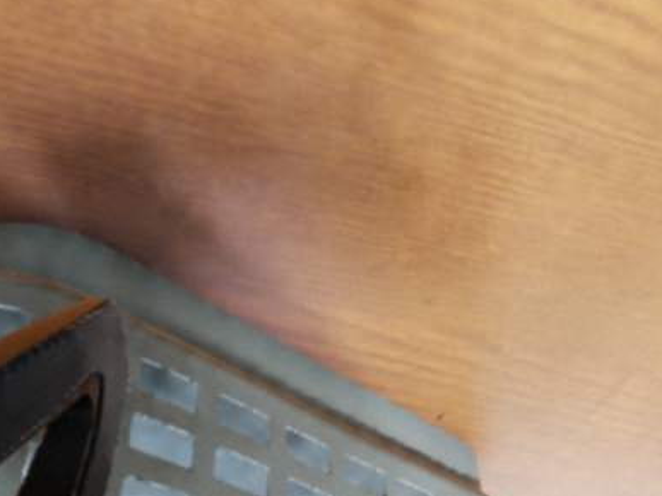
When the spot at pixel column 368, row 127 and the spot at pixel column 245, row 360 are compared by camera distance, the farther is the spot at pixel column 245, row 360.
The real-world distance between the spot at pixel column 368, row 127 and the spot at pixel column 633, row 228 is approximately 4.5 inches.
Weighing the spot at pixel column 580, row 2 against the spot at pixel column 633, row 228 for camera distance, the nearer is the spot at pixel column 580, row 2.
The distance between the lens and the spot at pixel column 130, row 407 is 10.8 inches.
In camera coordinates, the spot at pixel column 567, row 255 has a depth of 12.3 inches.
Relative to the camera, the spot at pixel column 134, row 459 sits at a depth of 10.4 inches.
